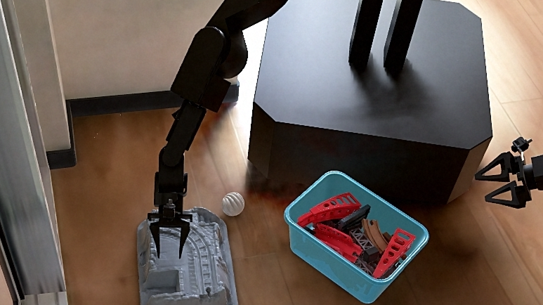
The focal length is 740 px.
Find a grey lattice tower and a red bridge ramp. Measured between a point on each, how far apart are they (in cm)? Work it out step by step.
Grey lattice tower: at (373, 250), depth ≈ 180.8 cm
Red bridge ramp: at (407, 244), depth ≈ 178.4 cm
Gap in the image plane ≈ 7.9 cm
Depth gap = 180.8 − 178.4 = 2.4 cm
Straight-line distance = √(gap in the image plane² + depth gap²) = √(7.9² + 2.4²) = 8.3 cm
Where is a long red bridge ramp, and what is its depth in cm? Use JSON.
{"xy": [305, 218], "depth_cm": 181.4}
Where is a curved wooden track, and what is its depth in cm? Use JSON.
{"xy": [378, 242], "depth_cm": 183.5}
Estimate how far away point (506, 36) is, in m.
2.514
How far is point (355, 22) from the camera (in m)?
1.923
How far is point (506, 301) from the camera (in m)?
1.867
